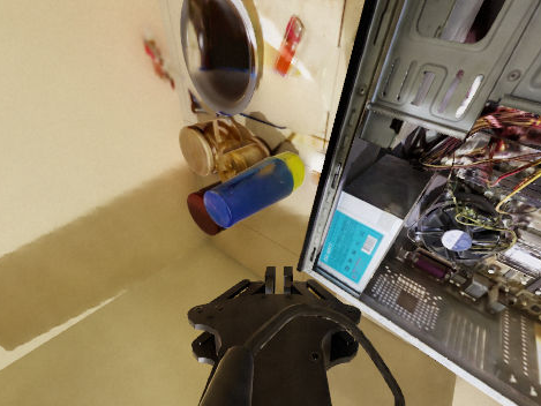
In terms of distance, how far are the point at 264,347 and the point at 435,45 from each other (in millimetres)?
218

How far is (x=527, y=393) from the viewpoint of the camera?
0.709 ft

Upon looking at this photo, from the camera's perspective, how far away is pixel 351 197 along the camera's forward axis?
255 millimetres

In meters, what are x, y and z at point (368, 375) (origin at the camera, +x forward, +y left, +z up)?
(0.432, -0.209, -0.364)

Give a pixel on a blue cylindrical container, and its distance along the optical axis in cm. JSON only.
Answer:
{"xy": [278, 173], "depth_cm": 43.2}

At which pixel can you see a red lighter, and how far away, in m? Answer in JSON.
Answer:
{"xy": [288, 52], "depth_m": 0.411}

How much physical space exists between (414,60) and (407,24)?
0.023m

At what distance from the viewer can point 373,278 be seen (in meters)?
0.338

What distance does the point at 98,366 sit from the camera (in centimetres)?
57.2

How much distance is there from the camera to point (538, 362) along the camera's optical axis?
0.244m

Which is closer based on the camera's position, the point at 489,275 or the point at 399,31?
the point at 399,31

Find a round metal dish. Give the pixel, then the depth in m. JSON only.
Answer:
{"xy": [210, 58], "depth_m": 0.543}

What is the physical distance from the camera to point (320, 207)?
27.2 cm

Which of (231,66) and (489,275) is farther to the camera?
(231,66)

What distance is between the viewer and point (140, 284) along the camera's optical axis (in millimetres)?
781

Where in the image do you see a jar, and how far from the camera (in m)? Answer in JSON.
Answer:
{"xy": [228, 134], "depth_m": 0.558}

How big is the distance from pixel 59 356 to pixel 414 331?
2.671ft

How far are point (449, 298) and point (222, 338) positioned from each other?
376 mm

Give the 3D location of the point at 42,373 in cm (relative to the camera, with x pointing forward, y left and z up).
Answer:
(56.4, 53.8, -41.4)

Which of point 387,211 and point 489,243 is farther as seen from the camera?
point 489,243

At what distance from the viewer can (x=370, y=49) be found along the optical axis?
0.184 m
